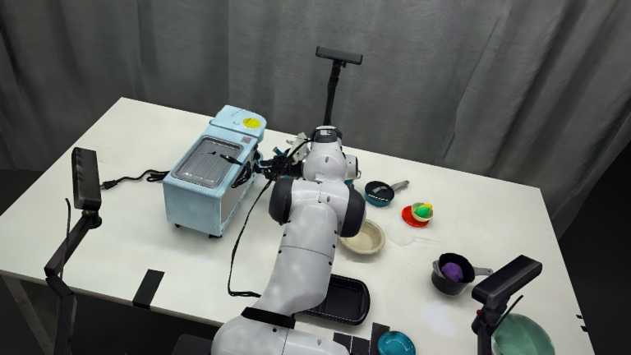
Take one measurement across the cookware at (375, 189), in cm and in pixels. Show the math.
Real size ≈ 11.2 cm
Endpoints: (366, 184), (393, 198)
Size in pixels = √((393 - 366)² + (198 - 184)²) = 30 px
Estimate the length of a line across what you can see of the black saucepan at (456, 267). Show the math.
Real size ≈ 11.7 cm
Endpoints: (447, 253), (467, 285)
Size in pixels = √((467 - 447)² + (285 - 253)²) = 38 px
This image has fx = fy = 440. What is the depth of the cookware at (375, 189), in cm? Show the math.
Distance from the camera = focal length · real size / size in pixels = 440 · 11.2 / 30 = 164.3 cm
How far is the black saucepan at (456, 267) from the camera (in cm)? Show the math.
Distance from the camera = focal length · real size / size in pixels = 440 · 11.7 / 38 = 135.5 cm
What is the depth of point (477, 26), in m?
1.633
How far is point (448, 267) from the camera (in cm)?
136.8
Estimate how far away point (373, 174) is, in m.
1.756
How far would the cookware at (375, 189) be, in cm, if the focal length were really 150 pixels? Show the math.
Distance from the camera = focal length · real size / size in pixels = 150 · 11.2 / 30 = 56.0 cm
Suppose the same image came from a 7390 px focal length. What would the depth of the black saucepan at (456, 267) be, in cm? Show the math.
Distance from the camera = focal length · real size / size in pixels = 7390 · 11.7 / 38 = 2275.3 cm
